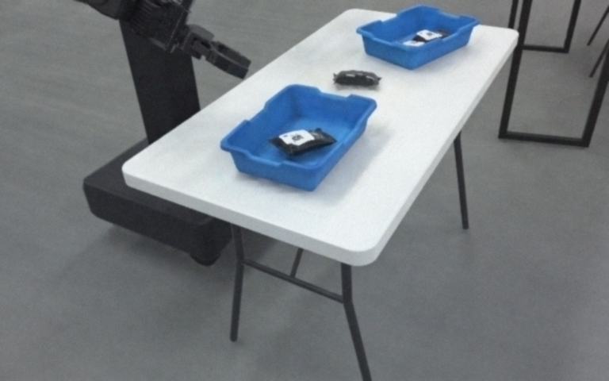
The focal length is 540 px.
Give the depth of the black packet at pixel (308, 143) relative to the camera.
1.18m
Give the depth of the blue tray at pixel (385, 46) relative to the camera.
1.57m
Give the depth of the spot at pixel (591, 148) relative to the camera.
2.54m
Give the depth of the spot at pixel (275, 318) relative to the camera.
1.81m
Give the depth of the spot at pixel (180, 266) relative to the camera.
2.04m
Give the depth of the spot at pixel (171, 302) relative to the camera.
1.89m
